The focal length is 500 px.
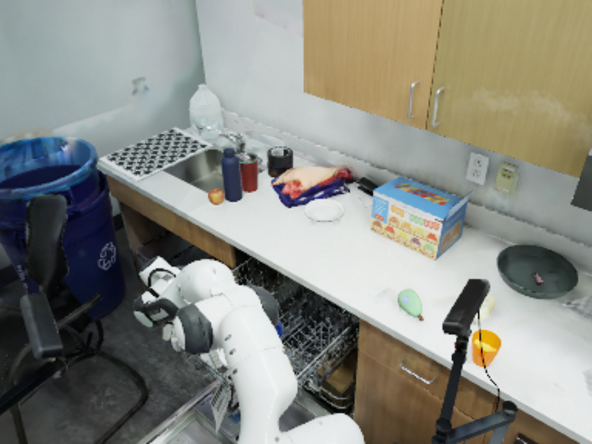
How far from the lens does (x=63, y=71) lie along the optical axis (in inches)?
110.25

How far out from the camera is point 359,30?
1.416m

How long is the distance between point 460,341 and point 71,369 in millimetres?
2072

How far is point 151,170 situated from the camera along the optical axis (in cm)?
227.0

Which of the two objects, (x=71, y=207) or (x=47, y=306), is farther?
(x=71, y=207)

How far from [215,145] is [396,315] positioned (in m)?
1.389

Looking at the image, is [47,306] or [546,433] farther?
[546,433]

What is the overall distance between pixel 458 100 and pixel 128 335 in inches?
81.85

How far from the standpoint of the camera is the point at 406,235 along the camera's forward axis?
1.747 metres

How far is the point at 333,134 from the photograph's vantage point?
2.159 metres

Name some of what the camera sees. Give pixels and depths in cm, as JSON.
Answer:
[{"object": "colourful box", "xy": [427, 210], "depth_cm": 165.1}, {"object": "wooden drawer", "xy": [398, 358], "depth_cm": 151.9}, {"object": "red tumbler", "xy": [252, 182], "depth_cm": 207.9}, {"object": "dark round pan", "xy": [557, 269], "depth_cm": 164.7}, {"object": "crumpled cloth", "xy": [312, 173], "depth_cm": 208.0}]

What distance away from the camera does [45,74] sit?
2737 millimetres

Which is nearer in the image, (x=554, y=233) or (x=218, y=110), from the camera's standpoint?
(x=554, y=233)

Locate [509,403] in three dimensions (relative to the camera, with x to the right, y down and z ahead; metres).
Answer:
(0.422, 0.358, 0.962)

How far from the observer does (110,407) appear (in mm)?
2303

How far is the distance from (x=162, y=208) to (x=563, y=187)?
1.538 metres

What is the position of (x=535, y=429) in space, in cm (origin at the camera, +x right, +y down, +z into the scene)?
(62.9, 54.4, 127.1)

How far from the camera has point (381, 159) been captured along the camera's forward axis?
6.684ft
